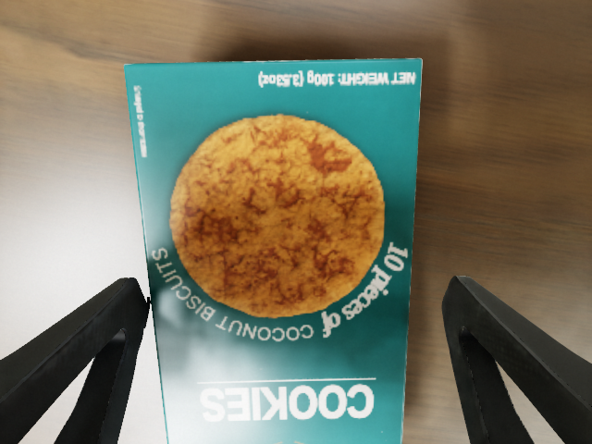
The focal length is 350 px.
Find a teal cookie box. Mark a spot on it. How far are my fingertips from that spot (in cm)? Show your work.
Where the fingertips would meet: pixel (294, 288), depth ≈ 10.3 cm
Teal cookie box: pixel (300, 290), depth ≈ 10.2 cm
Forward = object depth - fingertip depth = 10.2 - 10.3 = -0.1 cm
Right of the fingertips ≈ 0.2 cm
Down from the fingertips ≈ 0.1 cm
Straight-line distance = √(forward² + right² + down²) = √((-0.1)² + 0.2² + 0.1²) = 0.2 cm
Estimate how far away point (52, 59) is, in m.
0.128
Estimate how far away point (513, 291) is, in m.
0.149
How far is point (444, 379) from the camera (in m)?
0.158
